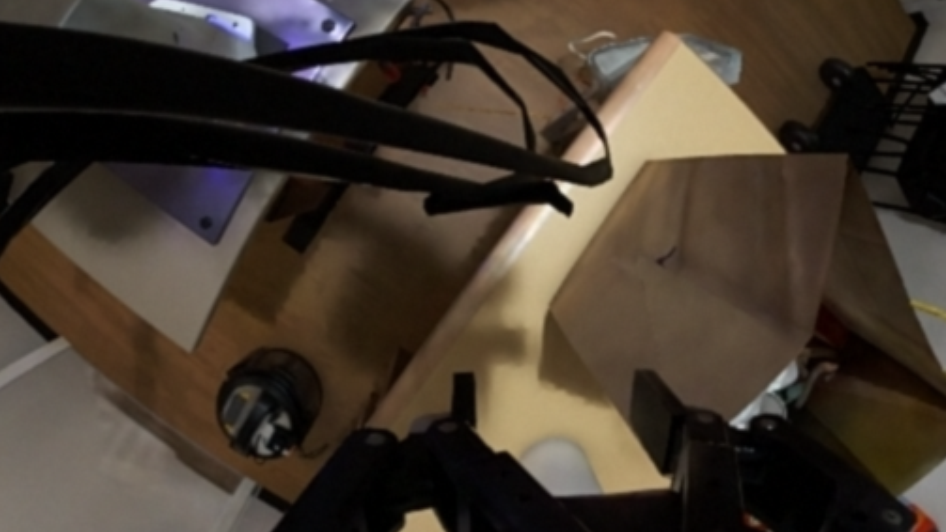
fingers -> the spot at (805, 386): lateral, vertical, depth?
right 32.4 cm, down 10.9 cm and forward 22.1 cm
How much should the claw move across and up or down to aim at the spot at (843, 279)?
right 24.6 cm and up 2.6 cm
Compute the distance along the gripper's forward axis from the finger tips to the spot at (882, 288).
approximately 6.5 cm
how far to strafe and how far to raise or lower to aim at the spot at (882, 288)
right 23.4 cm and up 3.1 cm
how much further does the gripper need to advance to be level with the spot at (843, 279)
approximately 11.8 cm
